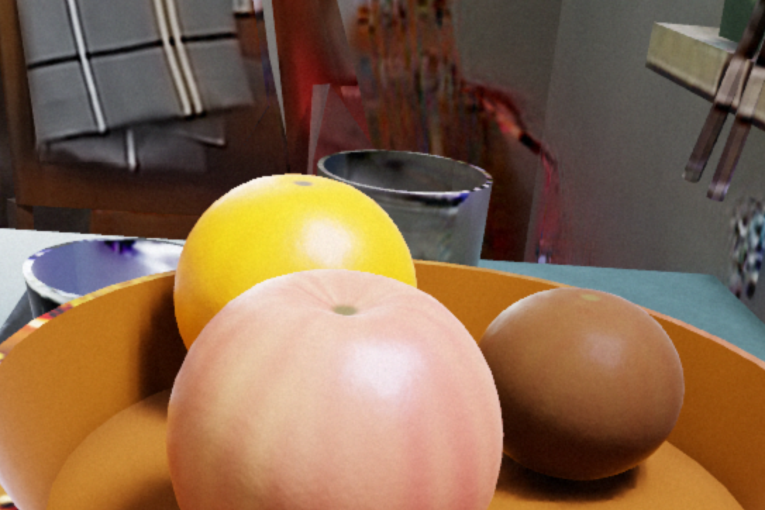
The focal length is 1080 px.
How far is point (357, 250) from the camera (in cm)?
31.5
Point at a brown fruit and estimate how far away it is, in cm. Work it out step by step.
Pixel: (626, 382)
Opposite edges: (563, 287), (608, 475)
Span in the image = sqrt((608 - 563)^2 + (475 - 287)^2) = 193 px
Actual span ≈ 5.7 cm
Depth = focal length * actual span / span in the image = 1080 * 5.7 / 193 = 31.9 cm
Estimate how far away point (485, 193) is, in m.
0.59
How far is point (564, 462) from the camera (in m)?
0.31
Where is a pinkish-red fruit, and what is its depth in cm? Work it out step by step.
Pixel: (385, 393)
Opposite edges: (166, 439), (502, 439)
Span in the image = 502 - 166 = 336 px
Actual span ≈ 7.5 cm
Depth = focal length * actual span / span in the image = 1080 * 7.5 / 336 = 24.1 cm
